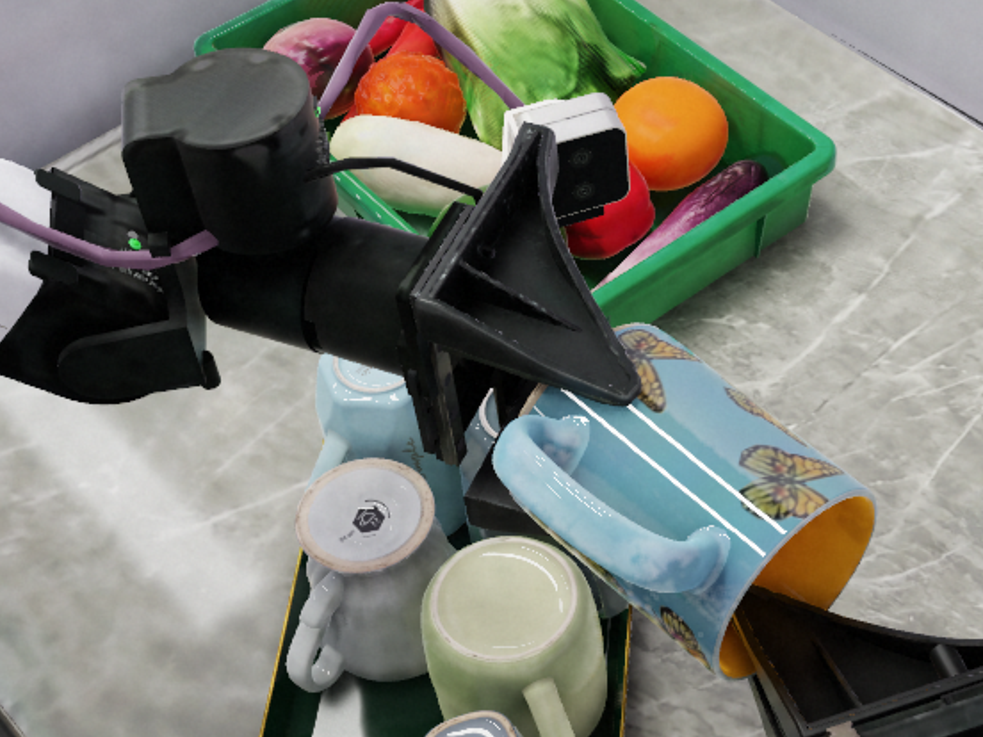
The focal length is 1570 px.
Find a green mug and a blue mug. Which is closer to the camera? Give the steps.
Green mug: at (503, 611), depth ≈ 74.3 cm
Blue mug: at (670, 463), depth ≈ 53.9 cm
Depths: 53.9 < 74.3
Closer to the camera: blue mug
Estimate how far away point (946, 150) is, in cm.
105.5
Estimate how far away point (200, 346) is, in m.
0.644
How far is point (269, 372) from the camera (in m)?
0.961
